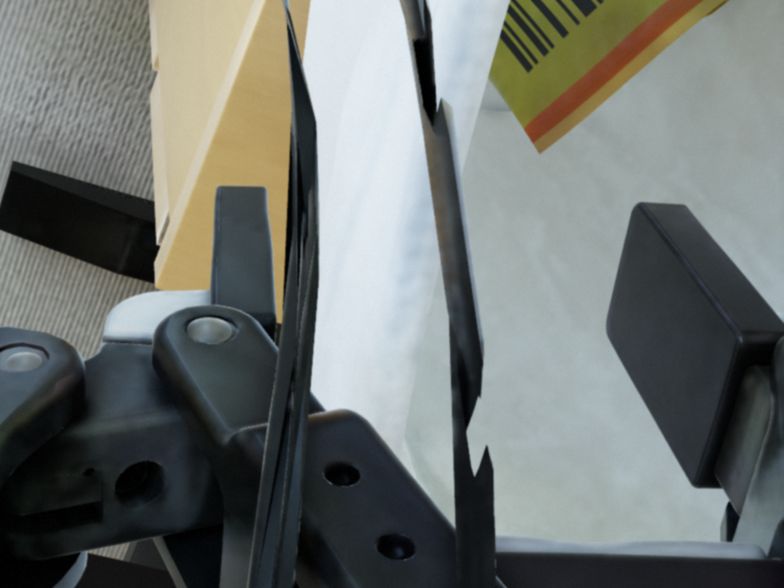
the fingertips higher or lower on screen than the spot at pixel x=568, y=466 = higher
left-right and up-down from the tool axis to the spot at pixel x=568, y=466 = right by 70mm, then down by 136mm
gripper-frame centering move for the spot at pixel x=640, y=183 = right by 124mm, then down by 100mm
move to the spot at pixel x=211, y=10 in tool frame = left by 33mm, then down by 84mm, then forward by 422mm
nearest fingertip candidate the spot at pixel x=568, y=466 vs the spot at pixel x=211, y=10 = the spot at pixel x=568, y=466
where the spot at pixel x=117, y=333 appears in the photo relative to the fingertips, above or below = below
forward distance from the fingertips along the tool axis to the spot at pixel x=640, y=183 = 248mm
